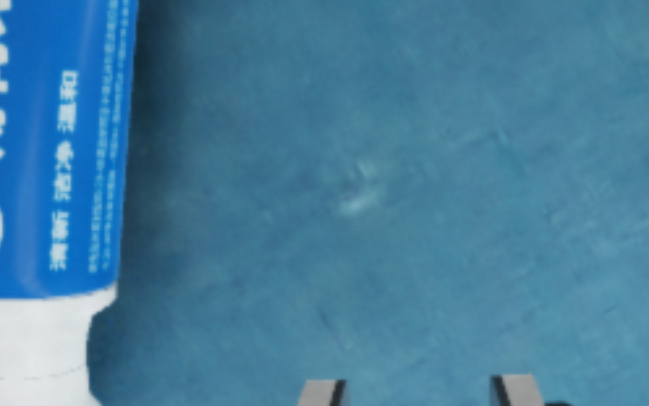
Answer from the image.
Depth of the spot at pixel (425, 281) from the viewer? roughly 211 mm
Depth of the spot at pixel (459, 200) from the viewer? roughly 207 mm
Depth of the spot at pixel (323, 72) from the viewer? roughly 205 mm
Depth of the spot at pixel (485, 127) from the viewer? roughly 204 mm
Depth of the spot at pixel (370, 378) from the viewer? roughly 217 mm
